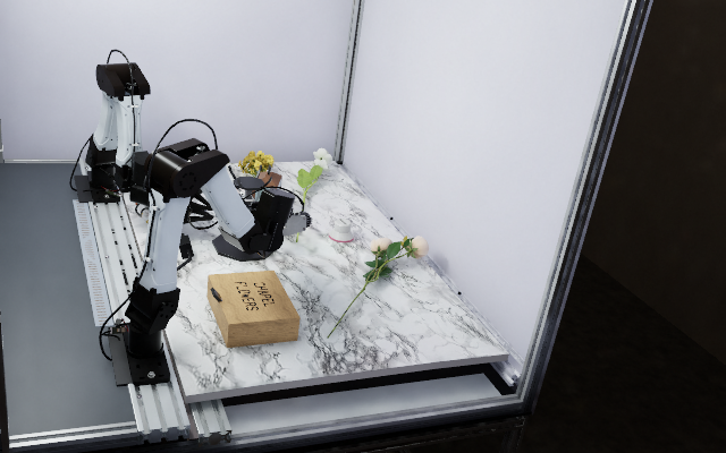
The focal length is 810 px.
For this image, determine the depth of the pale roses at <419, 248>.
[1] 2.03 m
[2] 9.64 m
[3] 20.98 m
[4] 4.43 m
1
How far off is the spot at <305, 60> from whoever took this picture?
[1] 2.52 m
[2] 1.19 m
1
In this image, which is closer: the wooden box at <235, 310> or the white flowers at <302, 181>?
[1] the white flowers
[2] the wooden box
2
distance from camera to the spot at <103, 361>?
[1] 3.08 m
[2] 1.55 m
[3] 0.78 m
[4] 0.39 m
2
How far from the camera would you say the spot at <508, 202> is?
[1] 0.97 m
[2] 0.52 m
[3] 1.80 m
3
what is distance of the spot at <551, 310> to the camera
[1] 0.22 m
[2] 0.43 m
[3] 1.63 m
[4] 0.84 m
3
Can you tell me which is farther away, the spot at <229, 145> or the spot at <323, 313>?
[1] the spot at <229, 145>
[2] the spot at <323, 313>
1
